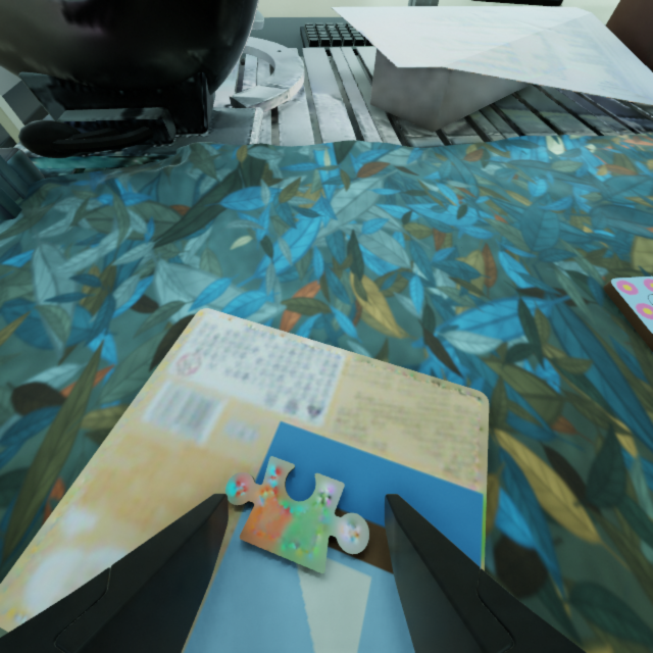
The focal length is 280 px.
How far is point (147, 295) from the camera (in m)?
0.160
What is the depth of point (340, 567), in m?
0.093
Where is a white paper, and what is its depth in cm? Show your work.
Position in the image: (409, 35)
Edge pixels: (339, 15), (640, 60)
Size in pixels = sqrt((640 - 339)**2 + (60 - 15)**2) = 304 px
Actual size ~ 31.9 cm
Distance = focal length * actual size / size in pixels = 280 * 31.9 / 304 = 29.4 cm
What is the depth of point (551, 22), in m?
0.304
